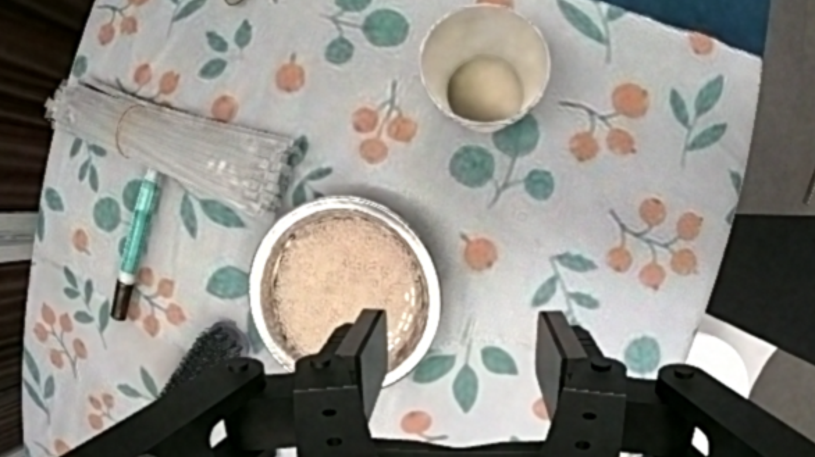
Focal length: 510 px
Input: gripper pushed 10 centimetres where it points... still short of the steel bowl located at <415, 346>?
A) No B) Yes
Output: B
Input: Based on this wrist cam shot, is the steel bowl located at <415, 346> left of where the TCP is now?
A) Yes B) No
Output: A
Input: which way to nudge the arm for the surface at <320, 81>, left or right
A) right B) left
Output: B
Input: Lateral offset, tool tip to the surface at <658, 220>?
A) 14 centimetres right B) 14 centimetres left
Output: A
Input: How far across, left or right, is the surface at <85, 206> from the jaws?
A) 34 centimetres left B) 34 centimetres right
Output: A
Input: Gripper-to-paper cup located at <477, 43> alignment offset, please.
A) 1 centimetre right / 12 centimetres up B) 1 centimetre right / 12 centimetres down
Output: A
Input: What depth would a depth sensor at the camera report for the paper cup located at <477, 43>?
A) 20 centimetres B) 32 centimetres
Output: B
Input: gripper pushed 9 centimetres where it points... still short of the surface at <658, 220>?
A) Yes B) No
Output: A
